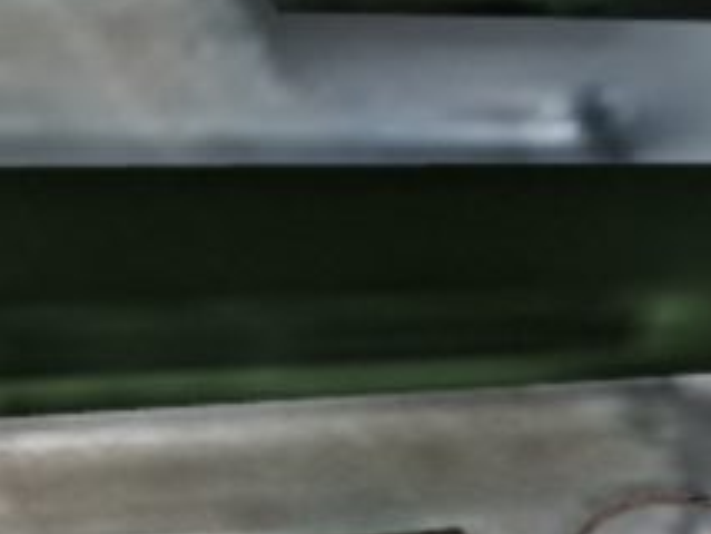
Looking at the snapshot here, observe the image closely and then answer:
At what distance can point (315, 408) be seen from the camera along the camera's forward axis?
1.376m

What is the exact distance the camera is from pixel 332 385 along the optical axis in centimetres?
138.9

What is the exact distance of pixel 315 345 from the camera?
4.459ft

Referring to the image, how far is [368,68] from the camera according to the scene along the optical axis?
1.044m

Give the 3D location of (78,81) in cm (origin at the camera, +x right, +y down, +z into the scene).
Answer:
(-15.7, -10.5, 96.1)

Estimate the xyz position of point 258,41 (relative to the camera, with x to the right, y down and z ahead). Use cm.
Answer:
(-5.6, -13.1, 100.0)

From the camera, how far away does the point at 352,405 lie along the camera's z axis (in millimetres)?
1393

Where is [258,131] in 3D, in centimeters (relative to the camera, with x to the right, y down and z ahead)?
(-5.8, -8.1, 103.3)

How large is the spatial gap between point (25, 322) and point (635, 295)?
535 millimetres

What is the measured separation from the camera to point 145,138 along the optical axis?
1.000 meters

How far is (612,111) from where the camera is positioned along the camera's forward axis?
3.756ft

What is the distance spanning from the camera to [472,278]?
4.571ft

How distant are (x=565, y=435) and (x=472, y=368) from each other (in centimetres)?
9.2

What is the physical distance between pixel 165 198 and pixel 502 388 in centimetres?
38.5

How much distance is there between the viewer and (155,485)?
1.236m
